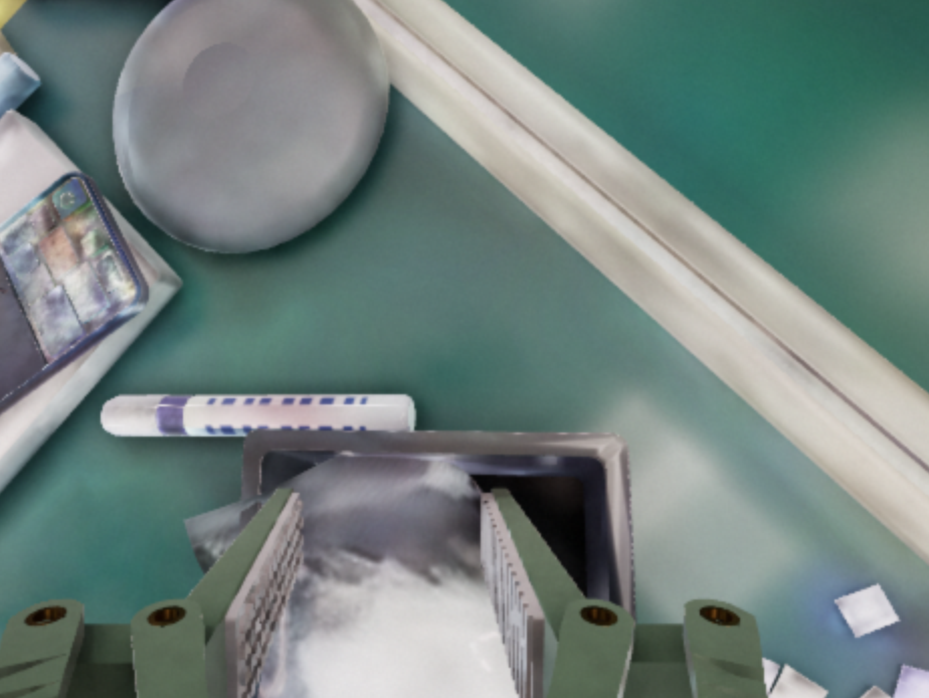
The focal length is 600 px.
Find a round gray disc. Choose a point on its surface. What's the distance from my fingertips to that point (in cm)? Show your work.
Where the fingertips would meet: at (392, 526), depth ≈ 17.8 cm
Round gray disc: at (266, 139), depth ≈ 23.8 cm
Forward = object depth − fingertip depth = 23.8 − 17.8 = 6.0 cm
Right of the fingertips ≈ -5.1 cm
Down from the fingertips ≈ -13.5 cm
Total distance = √(forward² + right² + down²) = √(6.0² + (-5.1)² + (-13.5)²) = 15.6 cm
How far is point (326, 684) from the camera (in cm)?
17.8
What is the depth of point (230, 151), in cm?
24.1
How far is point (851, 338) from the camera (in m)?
0.199
